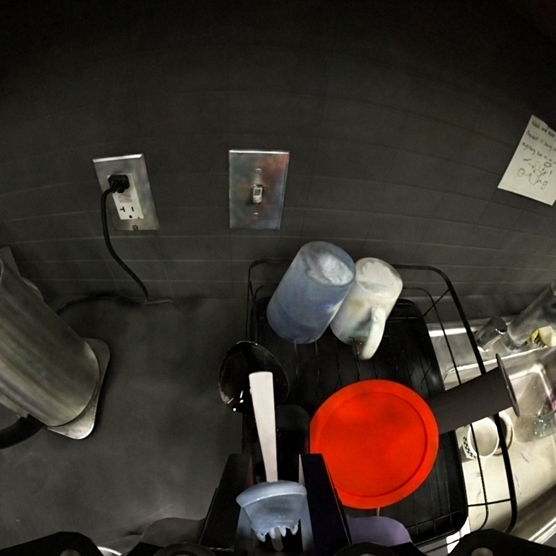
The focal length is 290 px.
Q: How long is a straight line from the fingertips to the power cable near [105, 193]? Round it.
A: 30 cm
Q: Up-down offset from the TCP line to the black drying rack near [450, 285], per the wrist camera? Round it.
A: up 6 cm
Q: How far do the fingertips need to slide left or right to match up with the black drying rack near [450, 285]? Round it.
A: right 26 cm
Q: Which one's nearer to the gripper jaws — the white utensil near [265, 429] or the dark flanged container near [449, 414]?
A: the white utensil
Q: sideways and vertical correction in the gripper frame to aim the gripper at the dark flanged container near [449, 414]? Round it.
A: right 20 cm, down 9 cm
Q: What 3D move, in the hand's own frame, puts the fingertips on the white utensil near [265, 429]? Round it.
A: left 1 cm, down 6 cm, forward 14 cm
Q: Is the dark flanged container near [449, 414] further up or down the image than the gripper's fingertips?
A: up
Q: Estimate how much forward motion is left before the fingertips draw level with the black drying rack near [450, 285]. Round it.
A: 31 cm
